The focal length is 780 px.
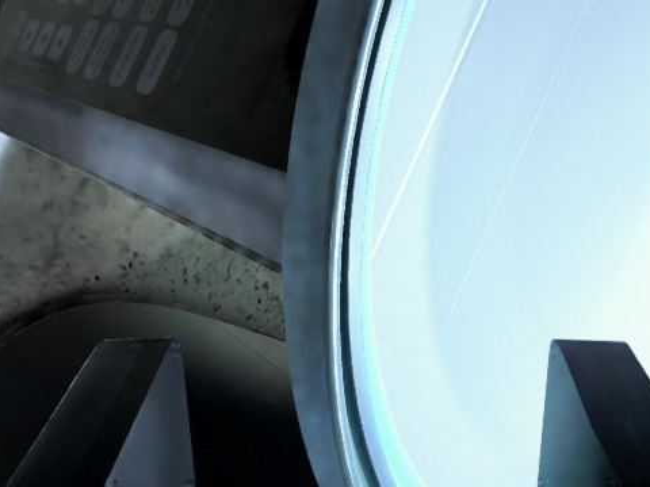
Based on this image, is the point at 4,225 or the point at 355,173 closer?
the point at 355,173

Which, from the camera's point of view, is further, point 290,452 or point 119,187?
point 290,452

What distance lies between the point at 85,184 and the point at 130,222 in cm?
3.2

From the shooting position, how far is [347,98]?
9.6cm

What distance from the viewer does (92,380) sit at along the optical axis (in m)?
0.068

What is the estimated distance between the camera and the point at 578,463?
6.3cm

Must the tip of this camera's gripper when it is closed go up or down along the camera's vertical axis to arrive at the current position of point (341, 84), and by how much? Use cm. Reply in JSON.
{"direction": "up", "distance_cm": 3.8}

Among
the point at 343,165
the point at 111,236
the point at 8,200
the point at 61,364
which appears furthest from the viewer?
the point at 111,236

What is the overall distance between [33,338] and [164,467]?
31.9cm

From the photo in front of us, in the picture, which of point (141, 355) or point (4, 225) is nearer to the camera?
point (141, 355)

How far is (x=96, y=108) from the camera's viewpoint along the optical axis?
0.698 ft

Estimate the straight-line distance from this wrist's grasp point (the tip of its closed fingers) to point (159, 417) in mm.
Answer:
22

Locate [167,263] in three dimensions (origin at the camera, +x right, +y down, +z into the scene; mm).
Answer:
(-86, 11, 432)

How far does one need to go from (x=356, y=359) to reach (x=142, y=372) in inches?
2.13

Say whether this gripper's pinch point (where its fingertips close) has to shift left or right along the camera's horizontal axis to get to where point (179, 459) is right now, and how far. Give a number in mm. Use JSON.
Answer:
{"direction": "left", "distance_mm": 18}

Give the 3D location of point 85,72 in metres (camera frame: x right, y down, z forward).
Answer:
(-0.068, -0.049, 0.227)

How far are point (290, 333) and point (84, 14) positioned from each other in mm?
168

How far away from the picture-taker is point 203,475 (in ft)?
0.890

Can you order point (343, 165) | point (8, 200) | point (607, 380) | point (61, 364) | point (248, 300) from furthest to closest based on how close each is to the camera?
point (248, 300) > point (8, 200) > point (61, 364) > point (343, 165) > point (607, 380)

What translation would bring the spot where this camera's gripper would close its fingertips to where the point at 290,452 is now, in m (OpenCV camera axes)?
(-0.016, 0.058, 0.205)

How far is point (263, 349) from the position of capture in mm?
416

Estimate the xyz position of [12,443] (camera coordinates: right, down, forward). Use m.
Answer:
(-0.126, 0.081, 0.321)

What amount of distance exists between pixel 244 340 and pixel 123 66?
229 mm

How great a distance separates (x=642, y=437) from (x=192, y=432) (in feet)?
0.828

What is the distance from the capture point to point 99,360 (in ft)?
0.233

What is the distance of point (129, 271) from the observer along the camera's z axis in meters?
0.420

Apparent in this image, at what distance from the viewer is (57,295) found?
0.399m
